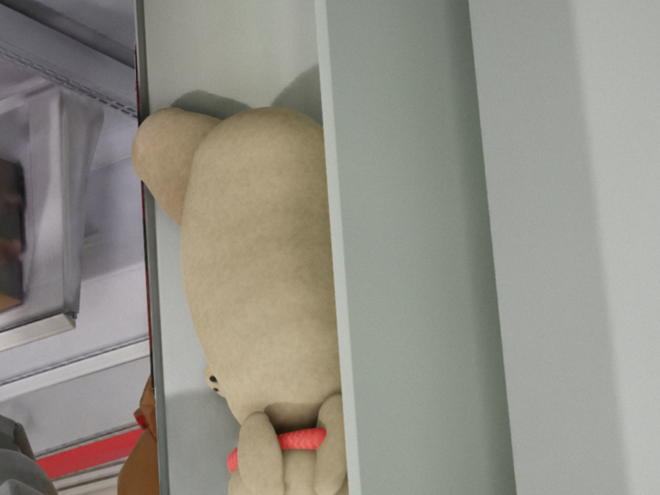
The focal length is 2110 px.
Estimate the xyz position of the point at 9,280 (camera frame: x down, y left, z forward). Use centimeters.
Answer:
(4.5, 44.3, 291.3)

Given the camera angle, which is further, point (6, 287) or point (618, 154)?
point (6, 287)

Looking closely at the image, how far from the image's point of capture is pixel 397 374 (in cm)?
168.2

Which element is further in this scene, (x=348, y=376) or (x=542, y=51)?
(x=542, y=51)

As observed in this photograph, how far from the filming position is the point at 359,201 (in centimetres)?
170.1

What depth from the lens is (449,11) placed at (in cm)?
191.6

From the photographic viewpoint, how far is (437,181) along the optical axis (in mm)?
1817

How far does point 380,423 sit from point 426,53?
1.247 feet

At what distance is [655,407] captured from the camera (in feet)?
5.37

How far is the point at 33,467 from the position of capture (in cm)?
197.9

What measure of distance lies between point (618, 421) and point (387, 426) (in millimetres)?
181

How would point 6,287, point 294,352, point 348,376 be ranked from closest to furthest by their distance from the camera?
point 348,376, point 294,352, point 6,287

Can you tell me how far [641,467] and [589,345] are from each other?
112 mm

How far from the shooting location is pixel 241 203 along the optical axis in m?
1.82

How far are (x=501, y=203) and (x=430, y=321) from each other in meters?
0.12

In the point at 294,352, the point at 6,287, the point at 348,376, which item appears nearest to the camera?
the point at 348,376

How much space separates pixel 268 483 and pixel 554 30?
1.482 ft

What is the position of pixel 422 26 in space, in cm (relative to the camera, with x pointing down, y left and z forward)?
(-19.5, -8.1, 186.5)

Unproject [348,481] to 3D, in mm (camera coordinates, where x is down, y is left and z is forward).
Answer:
(178, -14, 1605)

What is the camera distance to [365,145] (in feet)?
5.68

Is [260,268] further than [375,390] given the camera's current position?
Yes

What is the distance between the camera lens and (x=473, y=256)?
1836 mm

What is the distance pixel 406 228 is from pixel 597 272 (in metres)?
0.17
